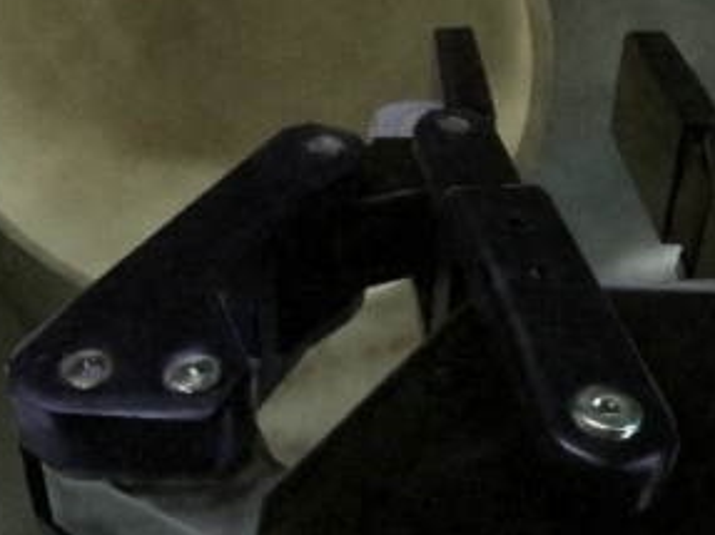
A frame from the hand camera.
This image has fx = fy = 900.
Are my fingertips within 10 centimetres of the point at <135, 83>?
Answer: No
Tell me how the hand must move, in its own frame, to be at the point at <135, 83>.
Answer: Left: 10.0 centimetres, down: 4.0 centimetres and forward: 7.7 centimetres
